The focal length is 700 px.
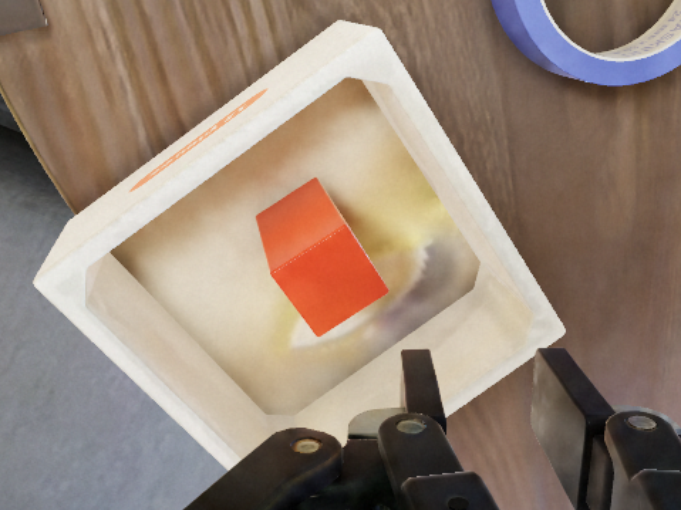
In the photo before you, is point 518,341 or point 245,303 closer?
point 518,341

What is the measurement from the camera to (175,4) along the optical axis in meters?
0.253

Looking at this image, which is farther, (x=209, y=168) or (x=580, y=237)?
(x=580, y=237)

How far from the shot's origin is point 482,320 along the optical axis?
0.285 m

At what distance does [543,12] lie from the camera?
0.832 ft

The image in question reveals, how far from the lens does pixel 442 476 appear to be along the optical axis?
0.330ft

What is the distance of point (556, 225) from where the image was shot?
31.2 cm

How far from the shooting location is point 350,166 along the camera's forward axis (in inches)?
10.92

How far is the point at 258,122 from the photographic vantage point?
8.31 inches

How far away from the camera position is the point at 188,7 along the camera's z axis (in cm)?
25.4

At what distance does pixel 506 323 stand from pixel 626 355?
10.8 centimetres

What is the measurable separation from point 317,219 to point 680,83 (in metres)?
0.176

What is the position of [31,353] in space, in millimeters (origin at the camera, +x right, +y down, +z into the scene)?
(-422, 135, 969)

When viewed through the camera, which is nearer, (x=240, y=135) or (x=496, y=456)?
(x=240, y=135)

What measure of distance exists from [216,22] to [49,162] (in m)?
0.081

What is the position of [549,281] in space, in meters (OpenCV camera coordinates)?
(0.097, 0.013, 0.321)

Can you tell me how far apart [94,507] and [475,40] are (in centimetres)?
101.2
